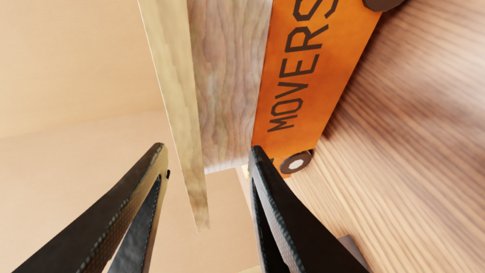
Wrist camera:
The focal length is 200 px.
Along the tool axis, the spot at pixel [395, 173] sits beyond the tool tip by 0.6cm.
The left/right displacement of the spot at pixel [395, 173] relative to the tool tip is 11.8cm to the right.
